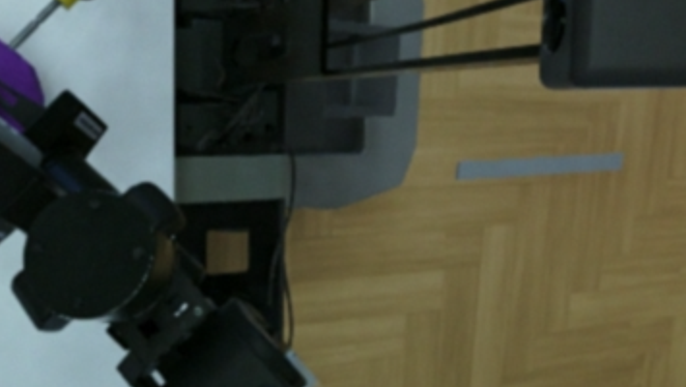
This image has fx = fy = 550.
Looking through the camera, the spot at pixel (200, 53) is about 604 mm away.
For the spot at pixel (648, 8) versus the spot at pixel (143, 107), closer to the camera is the spot at pixel (648, 8).
The z-distance from the camera to the spot at pixel (495, 372) is 1759 mm.
Seen from the camera, the spot at pixel (404, 20) lies at a depth of 1138 mm.
Measured from the camera, the spot at pixel (408, 188) is 1506 mm away.
